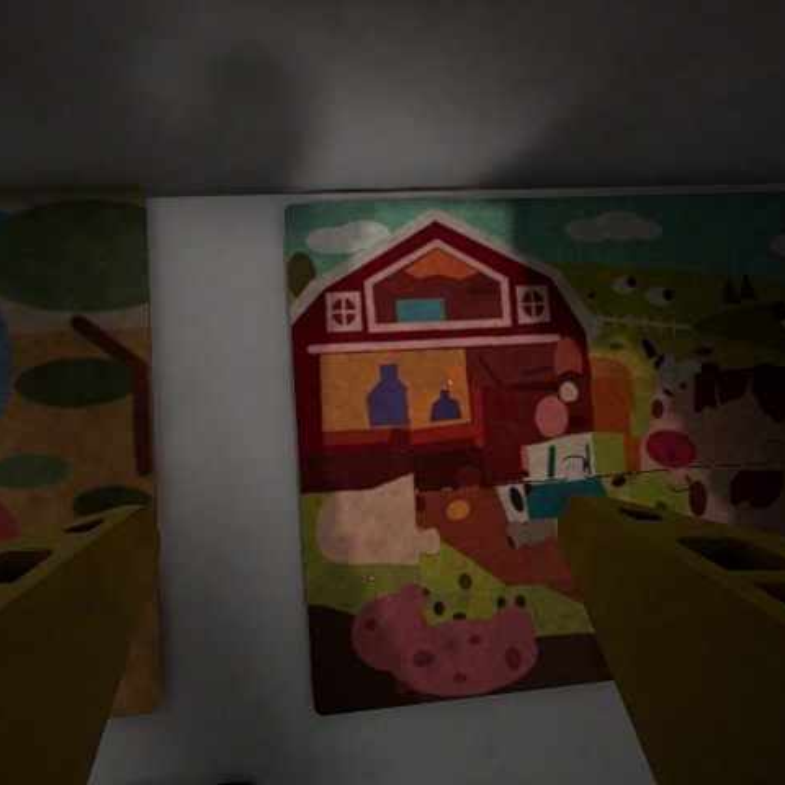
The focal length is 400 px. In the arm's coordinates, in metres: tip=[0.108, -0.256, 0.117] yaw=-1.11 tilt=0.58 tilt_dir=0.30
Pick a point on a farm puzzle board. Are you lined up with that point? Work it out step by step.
Farm puzzle board: pixel (723, 269)
Where the gripper would land: (331, 472)
Offset right in the image ≈ 0.201 m
Offset up in the image ≈ 0.094 m
Image right, in the arm's axes = (cos(yaw), sin(yaw)) = (cos(-1.11), sin(-1.11)) = (0.445, -0.896)
Image up, in the arm's axes = (-sin(yaw), cos(yaw)) = (0.896, 0.445)
Move = offset right × image right + offset up × image up = 0.201 × (0.445, -0.896) + 0.094 × (0.896, 0.445) = (0.174, -0.138) m
Target = tip + move = (0.108, -0.256) + (0.174, -0.138) = (0.282, -0.394) m
Length of the move = √(0.174² + (-0.138)²) = 0.222 m
Lined up (within 0.02 m)? 0.222 ≥ 0.02, so no
